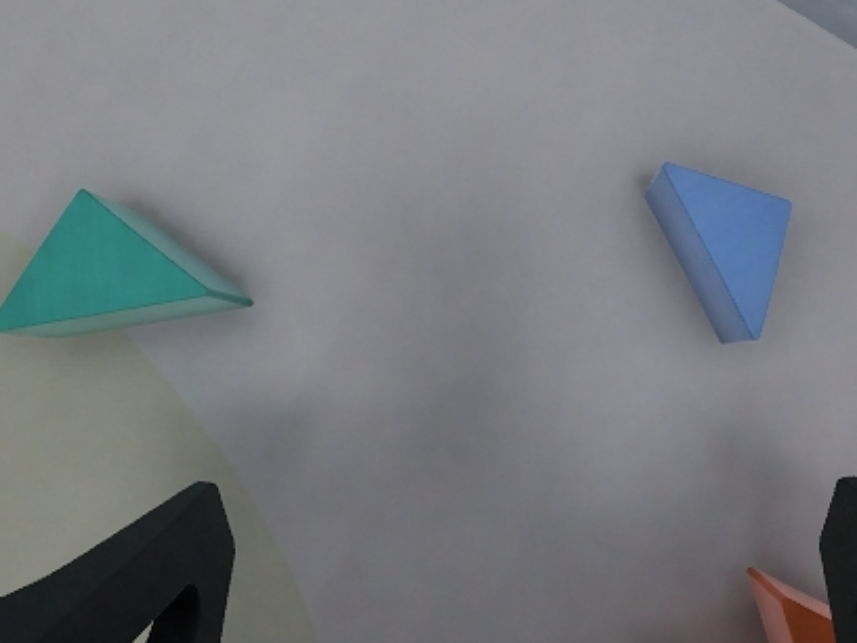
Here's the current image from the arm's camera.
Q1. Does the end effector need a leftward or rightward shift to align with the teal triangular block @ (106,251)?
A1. Left.

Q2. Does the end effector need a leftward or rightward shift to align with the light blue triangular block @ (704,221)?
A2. Right.

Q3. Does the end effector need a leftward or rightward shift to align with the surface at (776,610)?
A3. Right.

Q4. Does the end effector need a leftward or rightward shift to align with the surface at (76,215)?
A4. Left.

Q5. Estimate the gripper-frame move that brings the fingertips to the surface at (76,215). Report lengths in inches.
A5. Left 3.7 inches, up 0.7 inches, forward 2.4 inches.

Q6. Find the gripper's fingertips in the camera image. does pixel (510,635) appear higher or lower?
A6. Lower.

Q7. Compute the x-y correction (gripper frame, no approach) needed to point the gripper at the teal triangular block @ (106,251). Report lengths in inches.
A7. Left 3.4 inches, up 0.5 inches.

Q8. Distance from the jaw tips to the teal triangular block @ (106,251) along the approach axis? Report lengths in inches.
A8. About 2.2 inches.

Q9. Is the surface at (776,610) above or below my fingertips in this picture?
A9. Below.

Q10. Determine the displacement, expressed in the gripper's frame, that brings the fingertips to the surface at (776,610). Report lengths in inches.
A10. Right 2.0 inches, down 2.0 inches, forward 0.8 inches.

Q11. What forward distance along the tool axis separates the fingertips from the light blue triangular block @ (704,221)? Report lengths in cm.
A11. About 6.0 centimetres.

